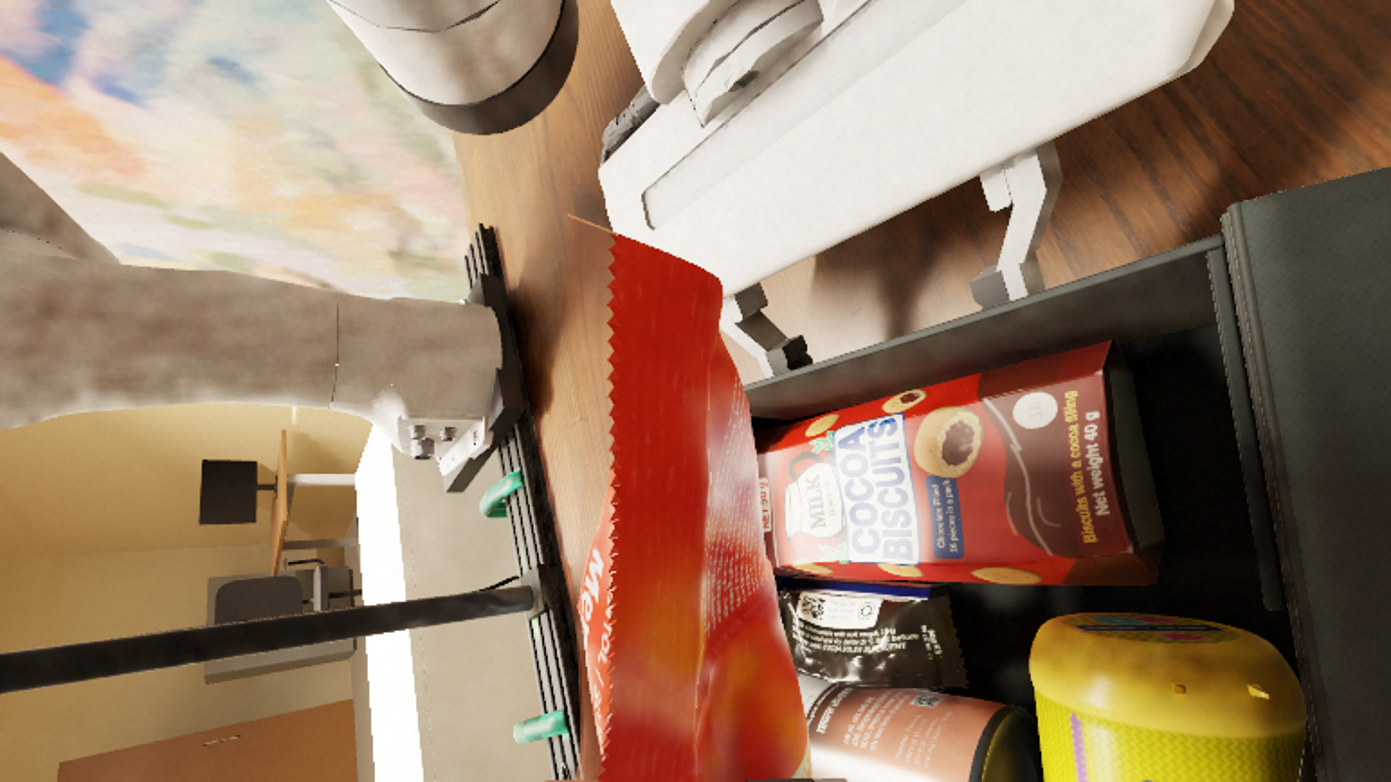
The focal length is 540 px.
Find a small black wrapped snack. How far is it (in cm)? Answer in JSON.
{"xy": [930, 658], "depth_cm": 19.7}
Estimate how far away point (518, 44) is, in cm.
21.7
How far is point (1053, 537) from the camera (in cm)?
16.4
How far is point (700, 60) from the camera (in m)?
0.17
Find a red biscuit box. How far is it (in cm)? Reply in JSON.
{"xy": [894, 509], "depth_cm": 20.5}
